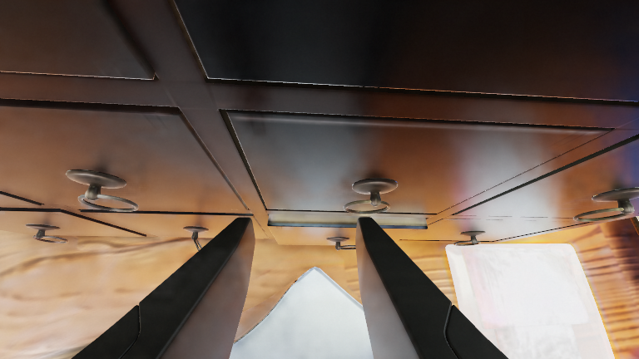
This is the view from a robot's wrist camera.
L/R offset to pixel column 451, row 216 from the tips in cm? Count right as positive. 7.6
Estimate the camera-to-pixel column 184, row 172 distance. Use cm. 8.9
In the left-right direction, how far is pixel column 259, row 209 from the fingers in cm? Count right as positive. -2.6
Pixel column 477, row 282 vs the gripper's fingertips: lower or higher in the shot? lower
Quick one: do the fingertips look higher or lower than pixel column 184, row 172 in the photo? lower
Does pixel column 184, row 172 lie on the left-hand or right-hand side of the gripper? left
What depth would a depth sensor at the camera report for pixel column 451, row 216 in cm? 14.9
